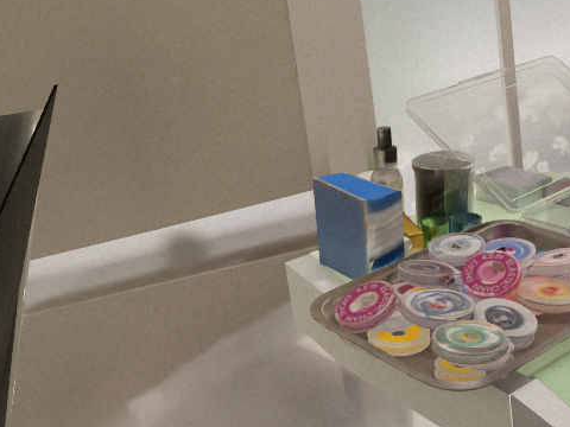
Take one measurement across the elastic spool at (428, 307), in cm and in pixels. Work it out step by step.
True size: about 6.2 cm
Endpoints: (400, 307), (474, 307)
Size in pixels = 474 - 400 = 74 px
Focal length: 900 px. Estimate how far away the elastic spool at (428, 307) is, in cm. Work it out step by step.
Distance = focal length * true size / size in pixels = 900 * 6.2 / 74 = 75.4 cm
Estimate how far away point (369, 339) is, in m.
0.768
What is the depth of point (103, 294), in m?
1.100
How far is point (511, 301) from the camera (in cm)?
78.1
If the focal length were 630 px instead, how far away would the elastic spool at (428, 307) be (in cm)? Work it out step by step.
Distance = focal length * true size / size in pixels = 630 * 6.2 / 74 = 52.8 cm
